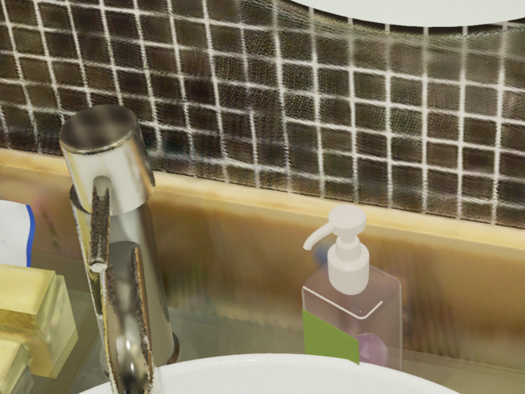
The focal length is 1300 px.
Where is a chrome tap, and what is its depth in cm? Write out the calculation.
Position in the image: (88, 149)
Endpoints: (76, 194), (154, 175)
Apparent size = √((154 - 76)² + (194 - 175)²) = 80 px
Physical size ≈ 4.6 cm
Depth = focal length · physical size / apparent size = 1300 · 4.6 / 80 = 74.7 cm
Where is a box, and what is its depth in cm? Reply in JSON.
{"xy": [24, 379], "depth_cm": 84.1}
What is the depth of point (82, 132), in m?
0.737
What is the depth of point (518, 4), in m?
0.690
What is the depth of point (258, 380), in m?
0.805
